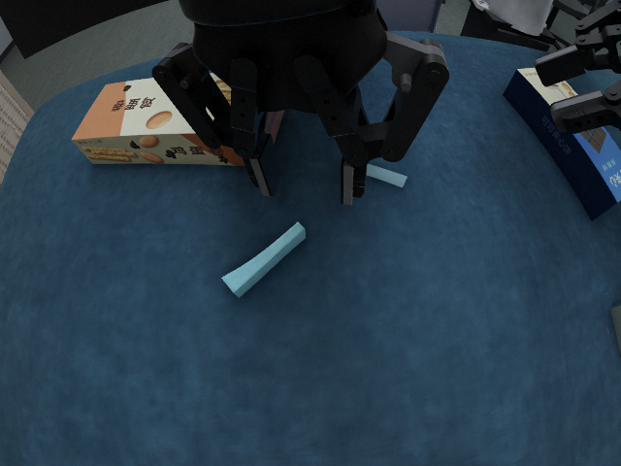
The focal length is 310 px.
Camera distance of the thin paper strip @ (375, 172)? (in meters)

0.285 m

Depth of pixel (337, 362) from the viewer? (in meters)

0.228 m

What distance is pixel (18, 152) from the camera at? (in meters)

0.334 m

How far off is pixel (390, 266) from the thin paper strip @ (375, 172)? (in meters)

0.090 m

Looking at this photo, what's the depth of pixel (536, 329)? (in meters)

0.230 m

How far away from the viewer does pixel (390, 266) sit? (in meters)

0.258 m

